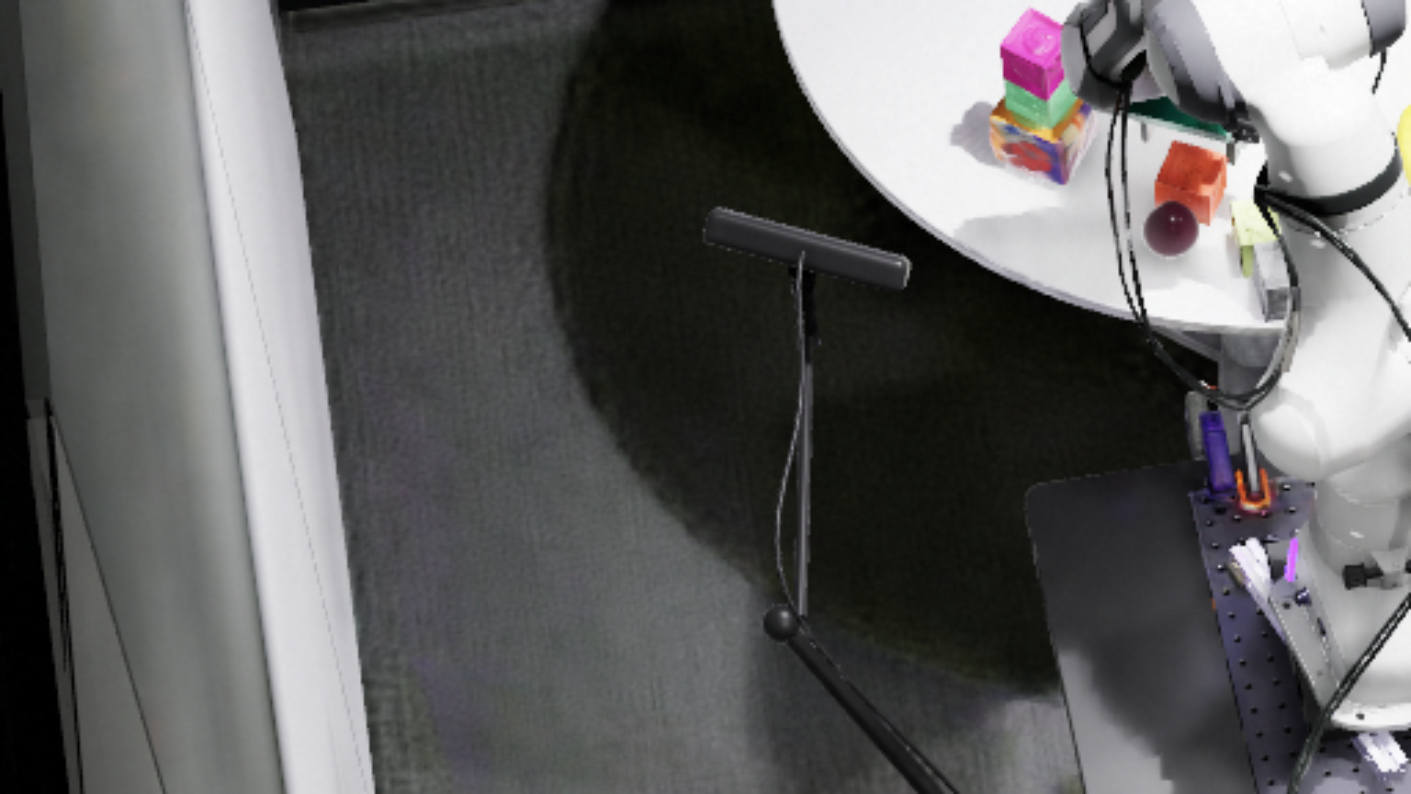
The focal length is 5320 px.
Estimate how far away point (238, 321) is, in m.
4.473
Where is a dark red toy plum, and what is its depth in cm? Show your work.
Pixel: (1175, 232)
Edge pixels: (1150, 250), (1191, 209)
Size in the image = sqrt((1191 - 1150)^2 + (250 - 209)^2) = 58 px
Physical size ≈ 5.5 cm
Depth = focal length * physical size / size in the image = 5320 * 5.5 / 58 = 504.5 cm
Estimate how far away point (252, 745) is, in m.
3.854
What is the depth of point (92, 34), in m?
3.362
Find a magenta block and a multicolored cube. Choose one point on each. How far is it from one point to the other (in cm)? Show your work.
Magenta block: pixel (1043, 78), depth ≈ 502.2 cm
Multicolored cube: pixel (1018, 136), depth ≈ 511.2 cm
Difference across the image ≈ 5.3 cm
Depth difference = 511.2 - 502.2 = 9.0 cm
Distance = sqrt(difference across the image^2 + depth difference^2) = sqrt(5.3^2 + 9.0^2) = 10.4 cm
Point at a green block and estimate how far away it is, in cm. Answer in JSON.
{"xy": [1015, 100], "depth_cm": 510.2}
